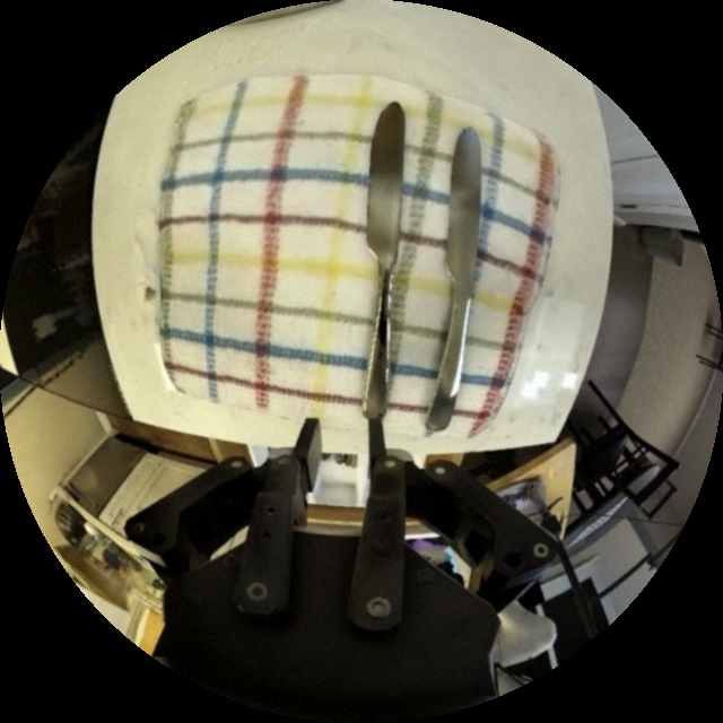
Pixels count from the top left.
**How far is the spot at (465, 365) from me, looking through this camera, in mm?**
Its depth is about 165 mm.

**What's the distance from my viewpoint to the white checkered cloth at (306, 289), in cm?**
The depth is 15 cm.

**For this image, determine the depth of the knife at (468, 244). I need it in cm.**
The knife at (468, 244) sits about 13 cm away.

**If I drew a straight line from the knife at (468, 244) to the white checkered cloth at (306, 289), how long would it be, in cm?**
Around 10 cm.

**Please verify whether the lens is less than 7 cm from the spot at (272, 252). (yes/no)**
no

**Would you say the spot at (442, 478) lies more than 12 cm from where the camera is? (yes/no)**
no

